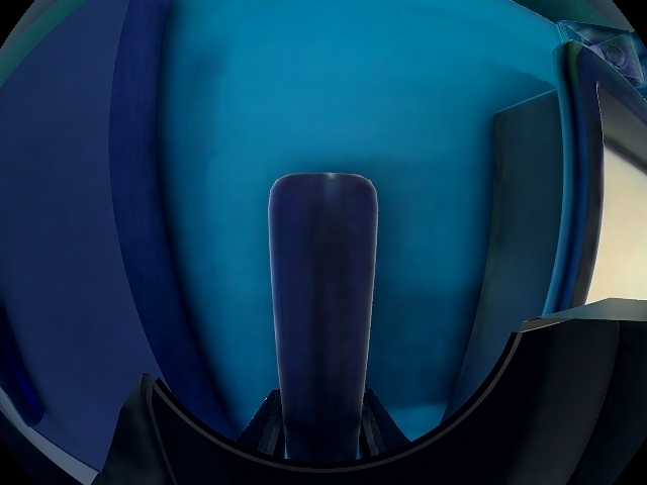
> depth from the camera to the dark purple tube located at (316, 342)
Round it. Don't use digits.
seven centimetres
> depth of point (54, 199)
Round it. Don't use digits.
six centimetres
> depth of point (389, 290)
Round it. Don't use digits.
eleven centimetres
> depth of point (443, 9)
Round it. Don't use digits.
eight centimetres
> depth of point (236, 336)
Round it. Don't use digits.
eleven centimetres
